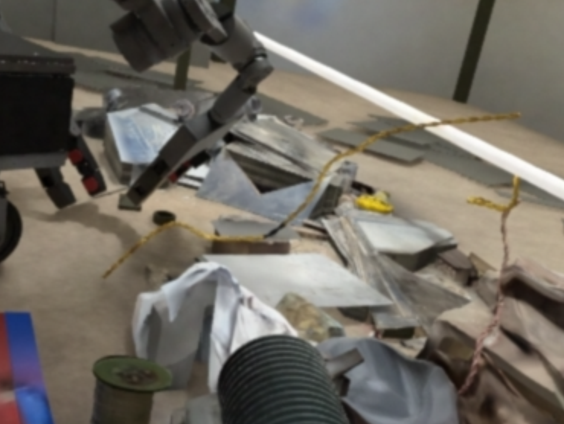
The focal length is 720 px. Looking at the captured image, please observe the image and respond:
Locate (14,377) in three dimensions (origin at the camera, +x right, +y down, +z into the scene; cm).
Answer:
(-34.7, 21.9, 97.7)

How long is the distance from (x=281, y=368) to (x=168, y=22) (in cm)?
56.2

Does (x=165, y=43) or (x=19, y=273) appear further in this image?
(x=19, y=273)

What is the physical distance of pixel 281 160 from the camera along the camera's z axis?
82.49 inches

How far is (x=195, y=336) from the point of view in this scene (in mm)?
1134

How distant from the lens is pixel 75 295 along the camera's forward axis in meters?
1.341

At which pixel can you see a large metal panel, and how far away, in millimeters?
(125, 124), 2163 millimeters

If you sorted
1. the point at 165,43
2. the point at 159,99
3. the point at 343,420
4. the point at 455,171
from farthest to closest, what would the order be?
1. the point at 455,171
2. the point at 159,99
3. the point at 165,43
4. the point at 343,420

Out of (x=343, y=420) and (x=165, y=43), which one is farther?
(x=165, y=43)

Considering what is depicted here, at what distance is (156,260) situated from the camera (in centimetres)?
155.5

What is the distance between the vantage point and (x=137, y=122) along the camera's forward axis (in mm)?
2201

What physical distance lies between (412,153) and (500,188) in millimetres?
400

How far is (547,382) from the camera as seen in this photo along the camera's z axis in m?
0.979

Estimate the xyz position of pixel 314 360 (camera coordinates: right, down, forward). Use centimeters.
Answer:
(4.2, 18.7, 89.5)

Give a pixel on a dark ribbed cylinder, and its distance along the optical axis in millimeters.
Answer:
(273, 406), 788 millimeters

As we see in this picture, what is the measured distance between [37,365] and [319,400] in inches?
16.73

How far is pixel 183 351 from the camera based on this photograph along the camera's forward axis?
111.8 cm

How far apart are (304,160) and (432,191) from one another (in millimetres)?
698

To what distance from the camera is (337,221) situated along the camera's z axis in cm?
189.6
